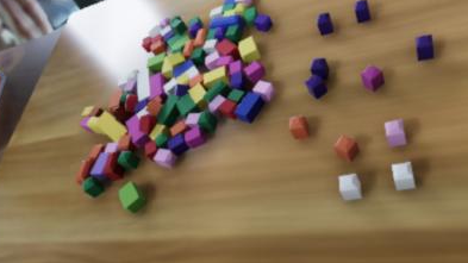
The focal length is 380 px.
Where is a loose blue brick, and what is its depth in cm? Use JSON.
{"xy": [255, 102], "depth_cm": 22.8}
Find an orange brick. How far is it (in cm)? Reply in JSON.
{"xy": [344, 150], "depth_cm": 18.4}
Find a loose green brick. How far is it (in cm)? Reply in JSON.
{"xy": [220, 85], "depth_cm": 24.4}
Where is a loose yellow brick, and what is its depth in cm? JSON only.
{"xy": [111, 130], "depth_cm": 26.4}
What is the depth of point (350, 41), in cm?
23.7
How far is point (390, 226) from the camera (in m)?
0.168
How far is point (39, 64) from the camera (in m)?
0.430
